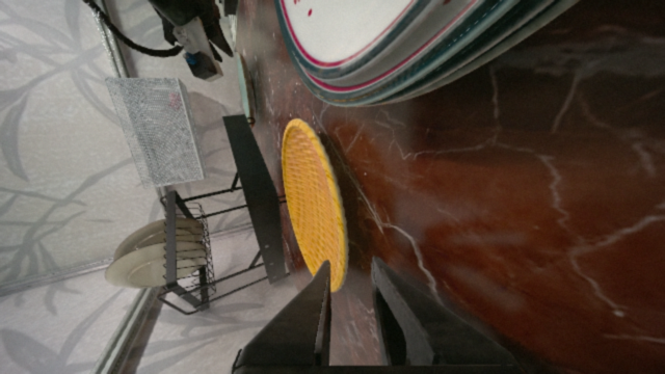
The distance from the fingertips to the woven round plate at (309,222) is 6 inches.
Pointing the fingers straight at the point at (356,113) calls for a shift of 0 inches to the right and 4 inches up.
To face the point at (343,163) head-on, the hand should translate 0 inches to the left and 2 inches up.
The straight-line distance between the gripper tips and the black dish rack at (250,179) is 11 inches.
